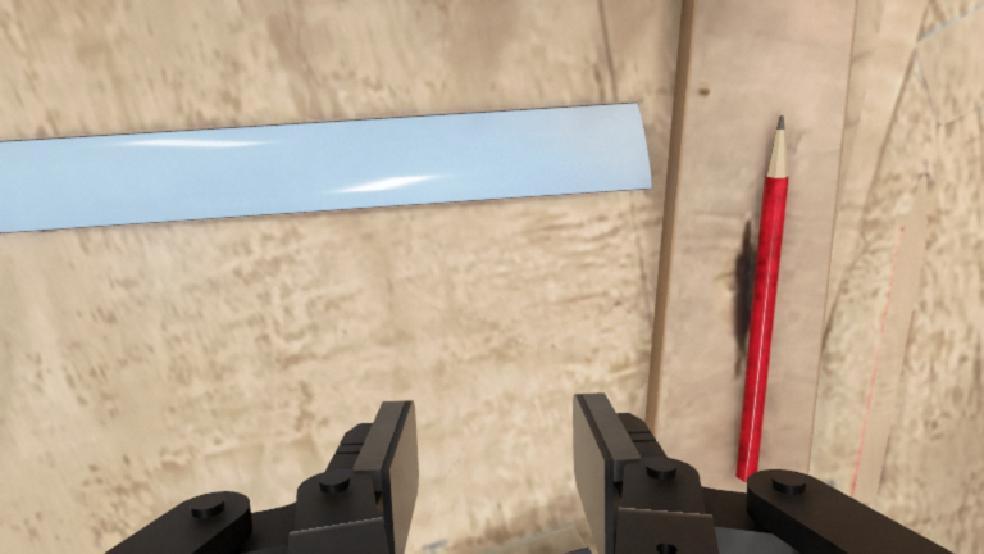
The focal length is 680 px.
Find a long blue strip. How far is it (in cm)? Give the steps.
Location: (121, 194)
Endpoints: (320, 122), (326, 211)
Apparent size = sqrt((326 - 320)^2 + (211 - 122)^2) = 89 px
Actual size ≈ 3.7 cm
Distance from the camera = focal length * actual size / apparent size = 680 * 3.7 / 89 = 28.3 cm
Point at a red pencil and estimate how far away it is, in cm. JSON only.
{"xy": [762, 300], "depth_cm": 28.1}
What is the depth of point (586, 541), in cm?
34.5
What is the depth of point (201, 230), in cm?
29.4
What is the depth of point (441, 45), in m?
0.274
